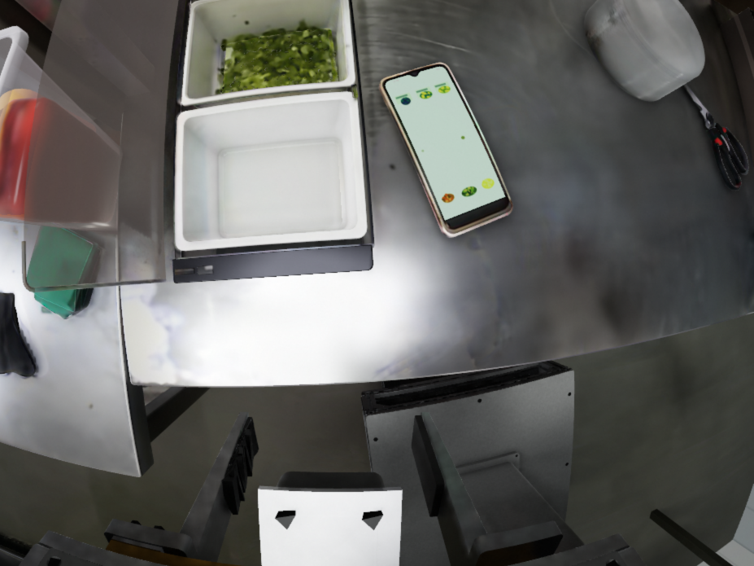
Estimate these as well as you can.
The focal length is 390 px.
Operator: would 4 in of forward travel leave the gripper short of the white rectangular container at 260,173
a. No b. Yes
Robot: b.
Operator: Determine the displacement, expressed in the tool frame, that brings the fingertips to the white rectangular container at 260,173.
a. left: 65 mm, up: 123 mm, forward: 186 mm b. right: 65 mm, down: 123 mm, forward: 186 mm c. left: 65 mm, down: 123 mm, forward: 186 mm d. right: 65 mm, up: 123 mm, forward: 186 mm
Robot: a.
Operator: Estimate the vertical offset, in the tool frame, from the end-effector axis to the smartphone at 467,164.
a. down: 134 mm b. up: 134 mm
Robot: b.
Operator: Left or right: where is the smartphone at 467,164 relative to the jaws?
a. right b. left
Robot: a.
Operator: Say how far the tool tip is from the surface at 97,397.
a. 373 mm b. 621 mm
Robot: a.
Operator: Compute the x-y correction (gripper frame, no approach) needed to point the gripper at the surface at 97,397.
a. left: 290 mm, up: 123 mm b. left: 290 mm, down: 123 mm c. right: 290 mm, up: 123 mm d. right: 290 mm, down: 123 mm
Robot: b.
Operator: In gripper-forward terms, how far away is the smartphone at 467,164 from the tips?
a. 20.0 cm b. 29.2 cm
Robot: a.
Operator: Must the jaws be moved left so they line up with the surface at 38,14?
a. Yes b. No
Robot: a.
